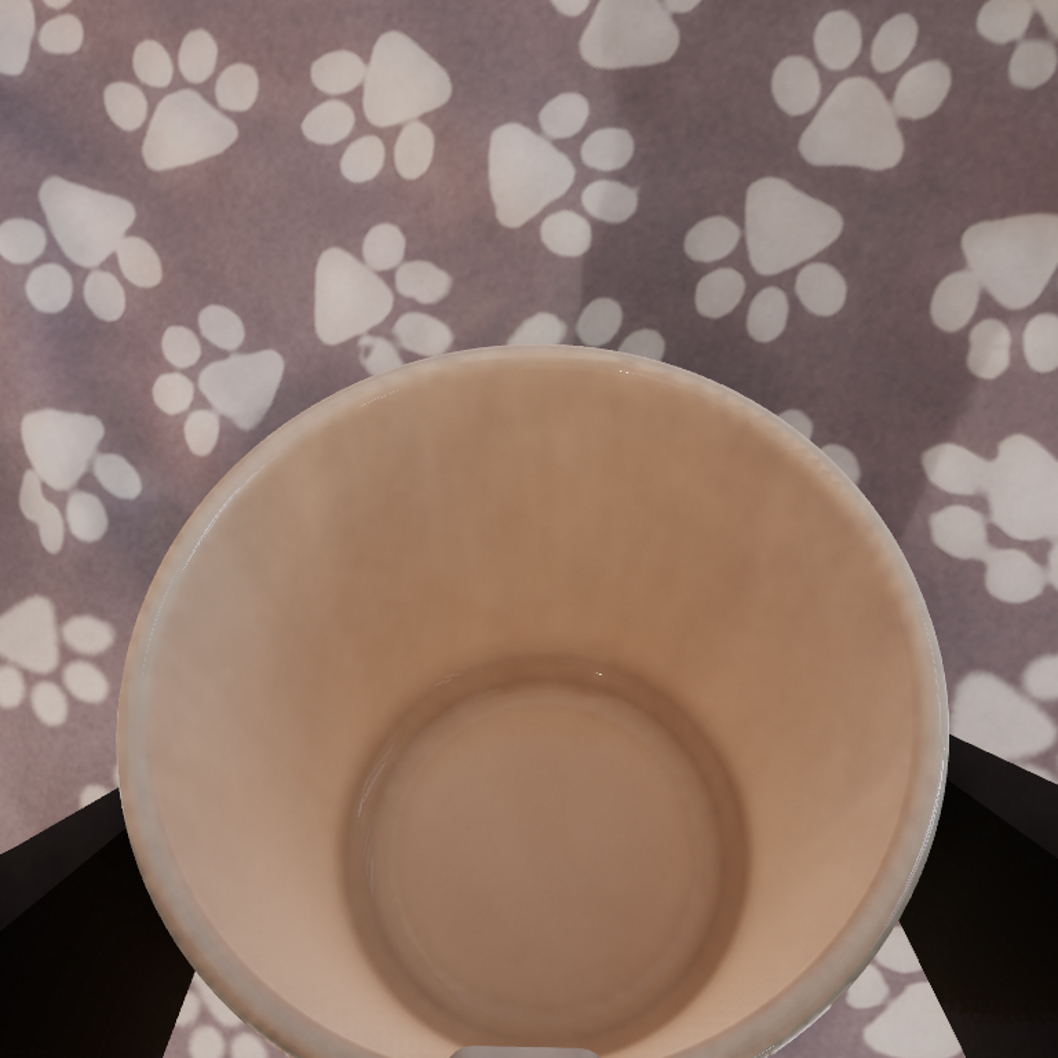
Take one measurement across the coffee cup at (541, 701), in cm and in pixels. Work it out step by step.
Real size ≈ 8.0 cm
Edges: (118, 701), (947, 701)
Apparent size = 947 - 118 = 829 px
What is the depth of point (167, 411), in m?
0.23
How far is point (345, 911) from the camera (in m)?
0.15
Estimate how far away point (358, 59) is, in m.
0.21
